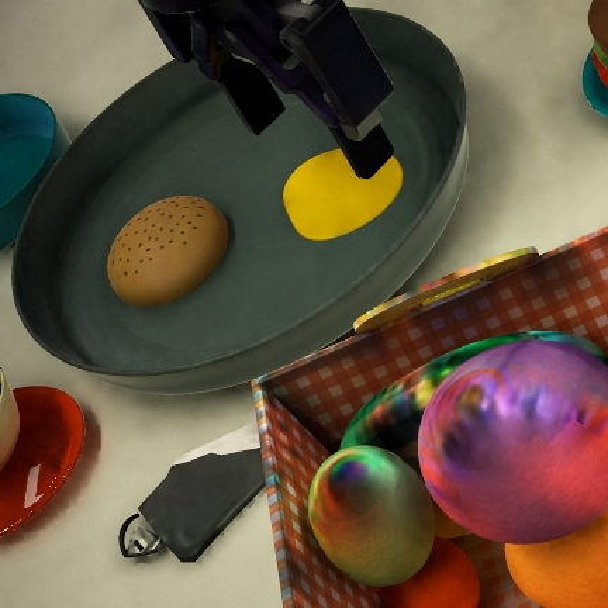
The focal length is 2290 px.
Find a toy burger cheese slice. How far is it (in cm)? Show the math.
Location: (321, 206)
Endpoints: (288, 216), (398, 161)
Size in pixels = sqrt((398 - 288)^2 + (216 - 161)^2) = 123 px
Actual size: about 6.1 cm
Distance from the camera = focal length * actual size / size in pixels = 2290 * 6.1 / 123 = 113.6 cm
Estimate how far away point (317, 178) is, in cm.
115.3
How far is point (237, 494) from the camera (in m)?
1.028
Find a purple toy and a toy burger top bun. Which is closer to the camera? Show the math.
Purple toy: pixel (549, 475), depth: about 82.1 cm
Toy burger top bun: pixel (148, 251), depth: about 113.6 cm
Depths: 82.1 < 113.6
Answer: purple toy
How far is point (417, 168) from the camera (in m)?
1.132
